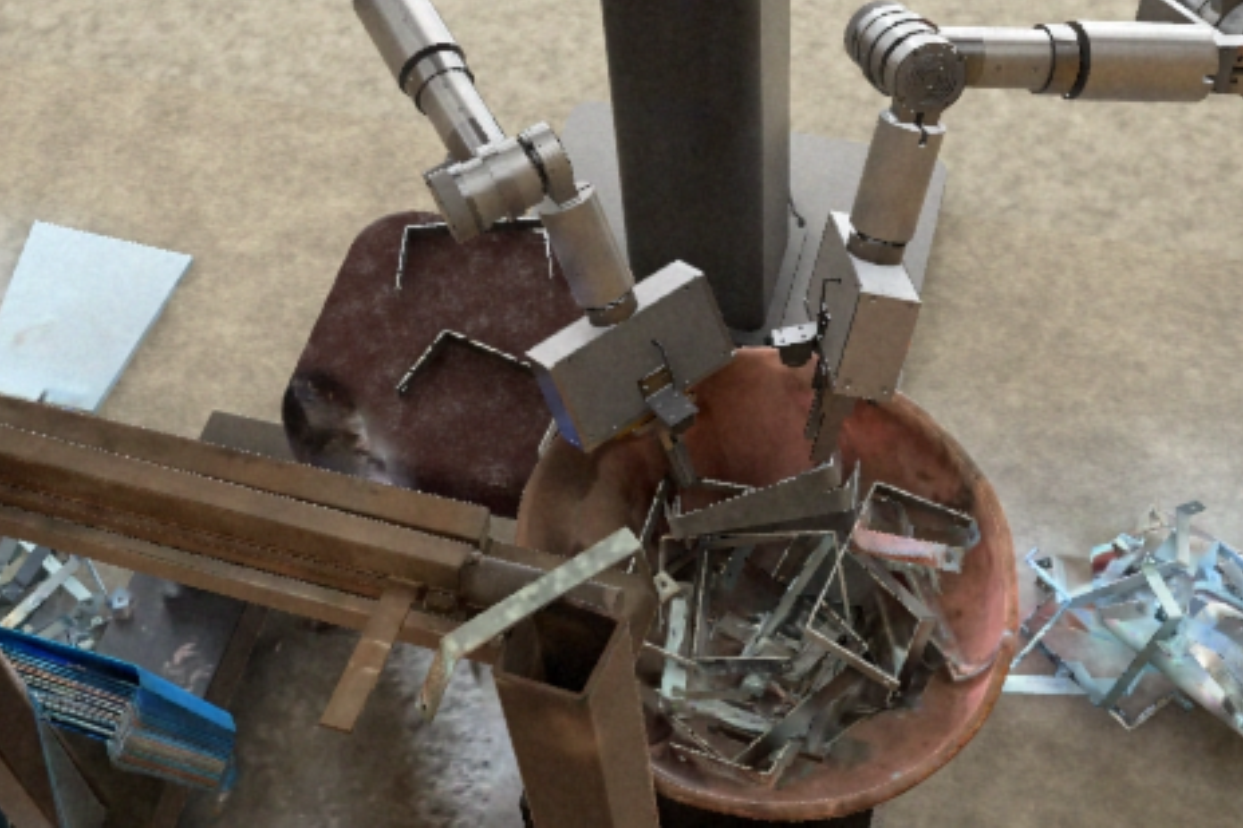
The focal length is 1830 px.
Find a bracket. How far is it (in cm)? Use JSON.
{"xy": [738, 507], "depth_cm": 147.2}
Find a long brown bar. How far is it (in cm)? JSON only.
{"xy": [376, 564], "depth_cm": 119.3}
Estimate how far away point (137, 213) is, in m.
2.469
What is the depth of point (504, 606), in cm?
111.4
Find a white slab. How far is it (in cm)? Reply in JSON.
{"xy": [38, 328], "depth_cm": 235.2}
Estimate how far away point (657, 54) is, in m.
1.820
